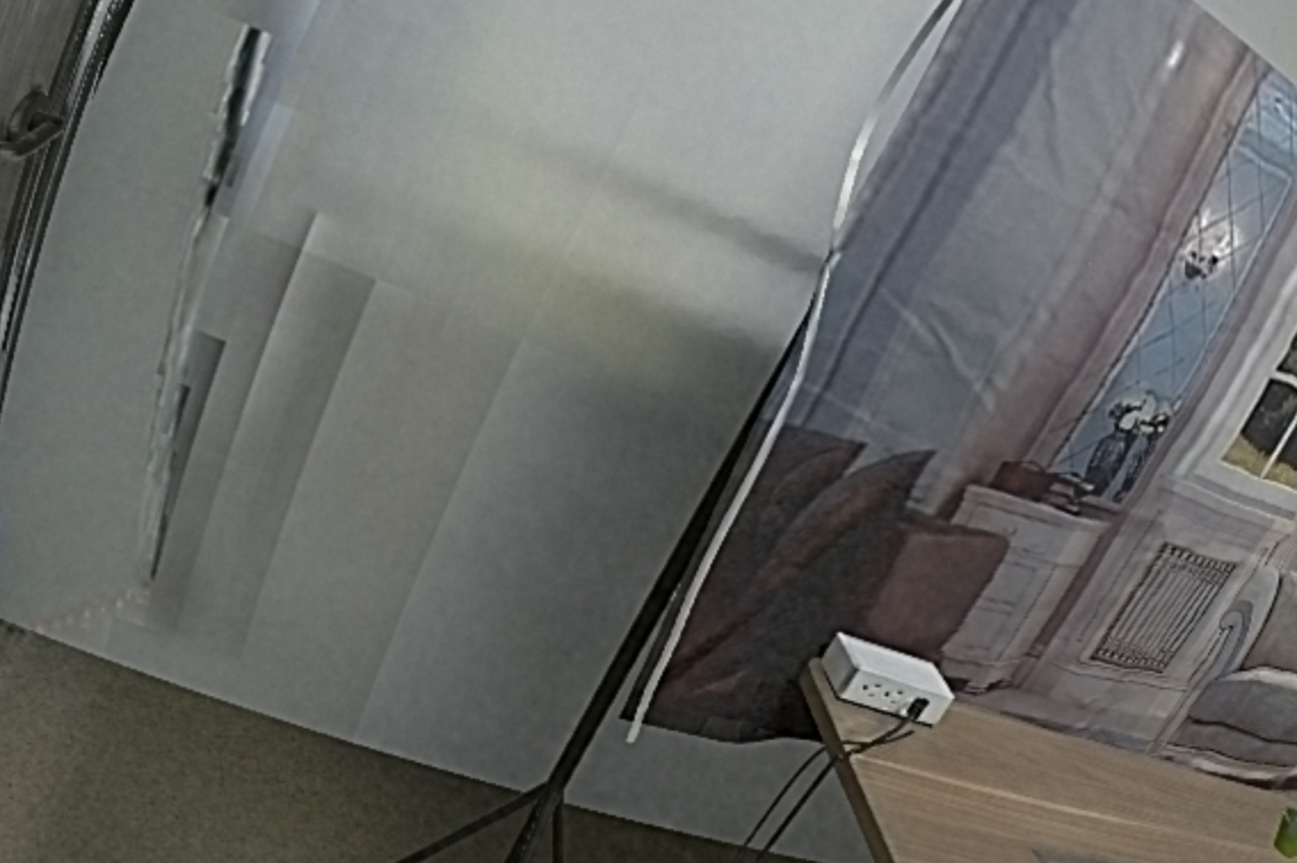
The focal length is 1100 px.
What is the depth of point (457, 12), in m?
1.466
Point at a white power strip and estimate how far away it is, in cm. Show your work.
Position in the image: (891, 692)
Edge pixels: (819, 660), (949, 703)
Size in the image = √((949 - 819)² + (703 - 660)²) = 137 px
Physical size ≈ 15.9 cm
Depth = focal length · physical size / size in the image = 1100 · 15.9 / 137 = 127.7 cm
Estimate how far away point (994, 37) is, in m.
0.937
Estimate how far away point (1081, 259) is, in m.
1.071
